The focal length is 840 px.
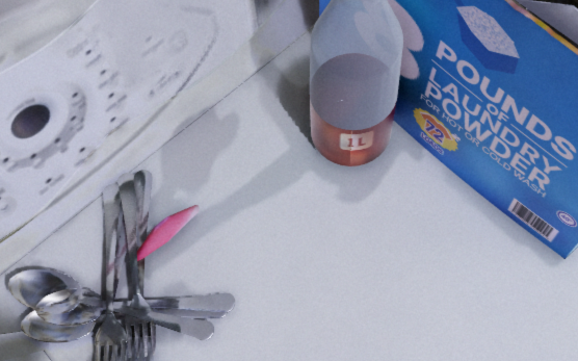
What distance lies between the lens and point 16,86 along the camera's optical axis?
25.35 inches

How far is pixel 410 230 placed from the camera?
71.2 cm

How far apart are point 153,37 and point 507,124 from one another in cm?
29.3

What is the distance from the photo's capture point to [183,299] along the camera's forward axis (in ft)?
2.248

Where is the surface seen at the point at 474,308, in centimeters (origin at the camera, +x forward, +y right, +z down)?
(68.4, 14.7, 10.2)

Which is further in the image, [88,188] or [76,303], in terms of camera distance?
[88,188]

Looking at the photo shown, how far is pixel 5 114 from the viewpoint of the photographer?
0.649 metres

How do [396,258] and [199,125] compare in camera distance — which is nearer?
[396,258]

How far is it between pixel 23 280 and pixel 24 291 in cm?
1.0

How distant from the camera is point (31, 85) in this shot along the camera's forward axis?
25.64 inches

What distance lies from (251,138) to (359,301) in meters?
0.174

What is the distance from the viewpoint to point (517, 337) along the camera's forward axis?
0.674 metres

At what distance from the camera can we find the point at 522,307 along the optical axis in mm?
683

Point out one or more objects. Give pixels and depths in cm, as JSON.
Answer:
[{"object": "bottle", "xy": [349, 99], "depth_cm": 62.2}]

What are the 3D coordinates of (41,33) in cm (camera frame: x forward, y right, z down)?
(63.9, -19.3, -11.4)

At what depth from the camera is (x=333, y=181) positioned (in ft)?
2.400

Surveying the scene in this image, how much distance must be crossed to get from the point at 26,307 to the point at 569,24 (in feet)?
1.558

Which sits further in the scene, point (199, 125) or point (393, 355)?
point (199, 125)
